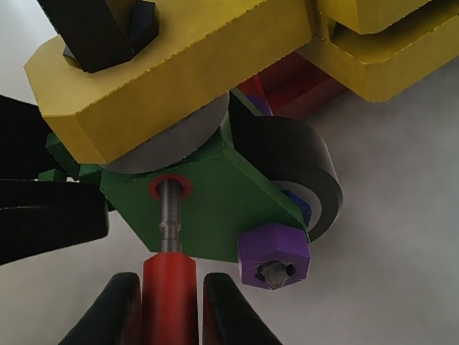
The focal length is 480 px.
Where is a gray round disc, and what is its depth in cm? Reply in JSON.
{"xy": [209, 119], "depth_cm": 13.2}
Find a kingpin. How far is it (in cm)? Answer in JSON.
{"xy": [88, 20], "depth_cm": 11.2}
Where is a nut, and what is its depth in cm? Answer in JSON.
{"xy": [275, 246], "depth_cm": 14.9}
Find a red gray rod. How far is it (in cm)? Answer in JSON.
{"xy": [179, 302], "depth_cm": 10.9}
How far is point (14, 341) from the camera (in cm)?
21.8
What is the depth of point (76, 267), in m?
0.235
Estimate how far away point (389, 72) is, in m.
0.123
